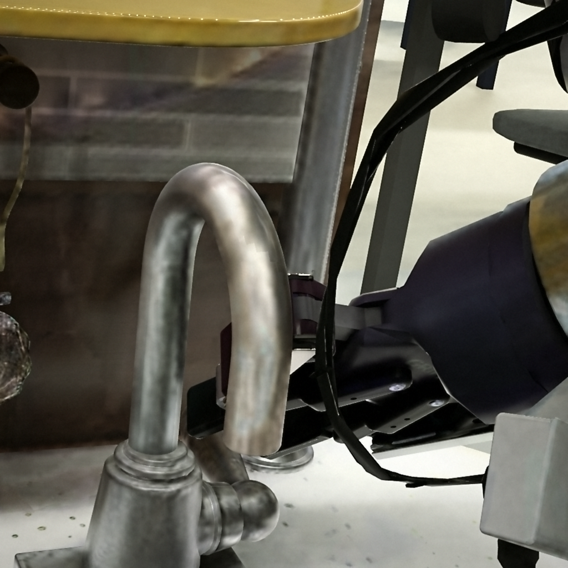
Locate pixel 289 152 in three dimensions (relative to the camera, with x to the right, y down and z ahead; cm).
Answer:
(0.3, -6.1, 60.6)

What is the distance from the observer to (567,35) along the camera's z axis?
340 mm

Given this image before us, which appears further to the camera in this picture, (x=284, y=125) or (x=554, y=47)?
(x=284, y=125)

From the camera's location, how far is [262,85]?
587 mm

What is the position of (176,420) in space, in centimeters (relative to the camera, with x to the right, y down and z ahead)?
(-4.1, 5.2, 49.9)

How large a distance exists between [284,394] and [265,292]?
0.112 feet

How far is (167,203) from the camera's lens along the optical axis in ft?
1.49

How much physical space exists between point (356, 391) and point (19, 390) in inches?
5.97

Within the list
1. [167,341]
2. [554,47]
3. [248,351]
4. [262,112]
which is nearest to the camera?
[554,47]

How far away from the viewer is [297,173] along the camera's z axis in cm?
61.1

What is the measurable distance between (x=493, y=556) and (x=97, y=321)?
217mm

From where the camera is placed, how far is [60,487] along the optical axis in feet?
2.01

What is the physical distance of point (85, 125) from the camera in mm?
560

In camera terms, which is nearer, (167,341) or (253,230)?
(253,230)

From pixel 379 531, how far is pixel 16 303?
0.20m

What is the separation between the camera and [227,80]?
57.9cm

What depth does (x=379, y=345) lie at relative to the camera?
47.0 cm
